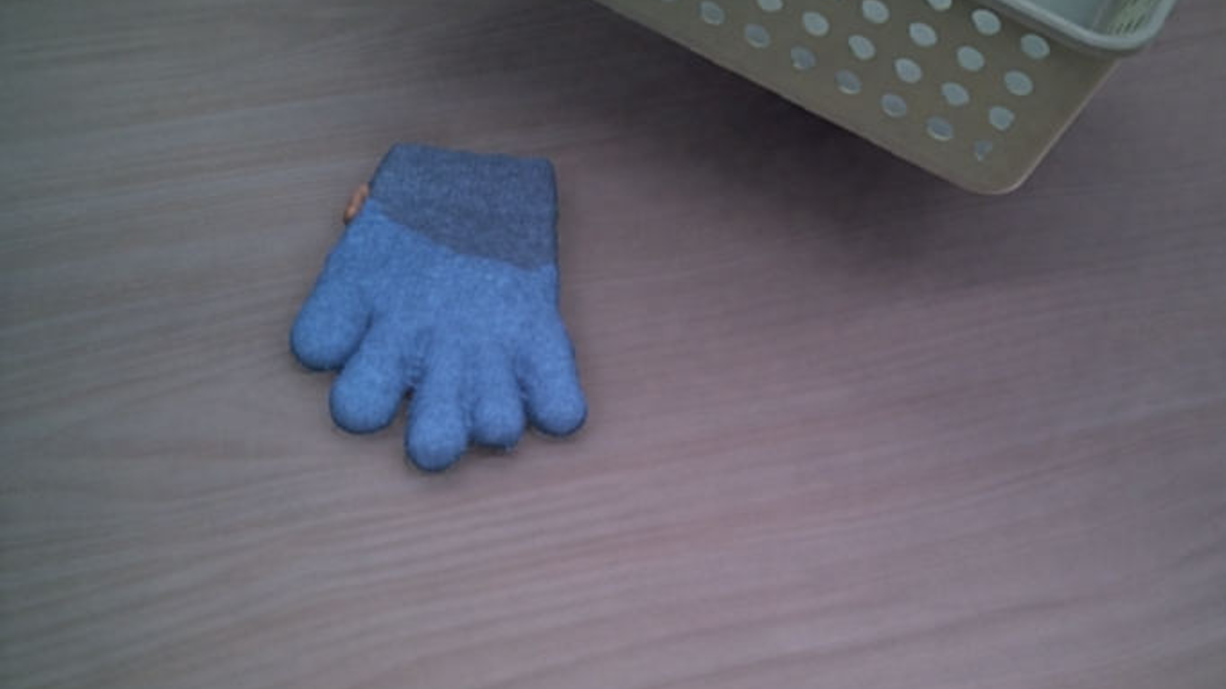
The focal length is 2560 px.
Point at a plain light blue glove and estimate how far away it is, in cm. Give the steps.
Position in the image: (450, 295)
Opposite edges: (293, 323), (560, 288)
Size in pixels = sqrt((560 - 293)**2 + (323 - 288)**2) = 269 px
Physical size ~ 8.2 cm
Distance from the camera = focal length * physical size / size in pixels = 2560 * 8.2 / 269 = 78.0 cm
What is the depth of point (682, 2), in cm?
74.7
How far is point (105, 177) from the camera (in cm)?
79.7
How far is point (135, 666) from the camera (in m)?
0.66
